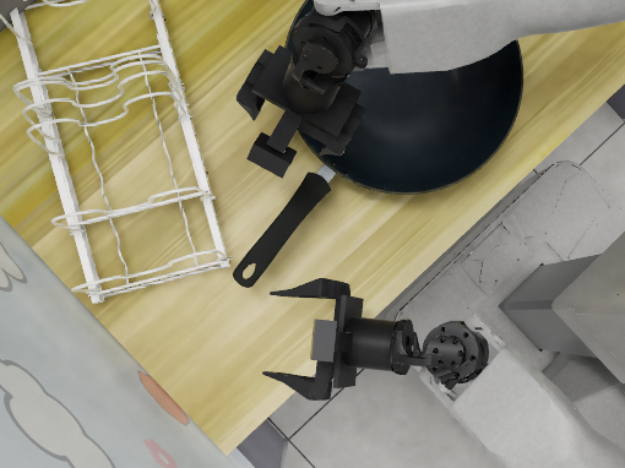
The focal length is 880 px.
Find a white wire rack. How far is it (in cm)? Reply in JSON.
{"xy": [60, 166], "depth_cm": 111.1}
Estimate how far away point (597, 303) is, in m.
1.03
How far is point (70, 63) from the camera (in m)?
1.15
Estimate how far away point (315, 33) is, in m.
0.80
